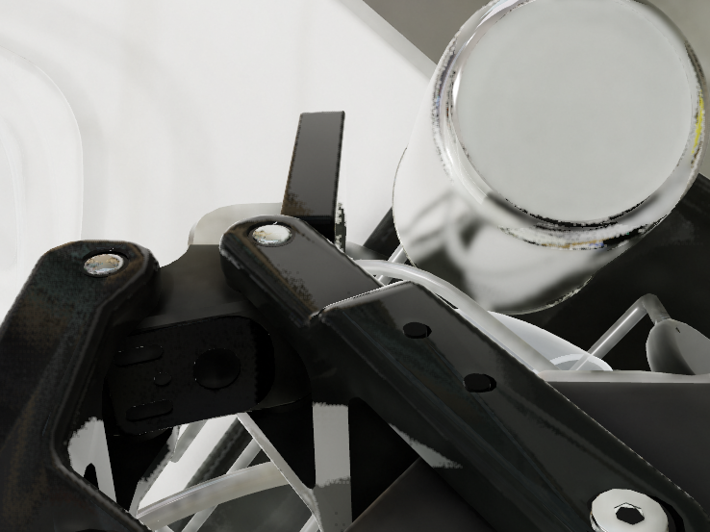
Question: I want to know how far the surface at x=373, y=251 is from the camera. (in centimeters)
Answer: 34.8 cm

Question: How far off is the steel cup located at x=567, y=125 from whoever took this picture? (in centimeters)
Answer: 19.7 cm

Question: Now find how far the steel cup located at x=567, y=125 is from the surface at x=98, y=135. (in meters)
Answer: 0.244 m

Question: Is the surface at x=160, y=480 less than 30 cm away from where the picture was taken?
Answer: no

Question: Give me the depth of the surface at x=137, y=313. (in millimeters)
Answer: 109 mm

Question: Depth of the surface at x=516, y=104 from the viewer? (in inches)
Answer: 7.8 in

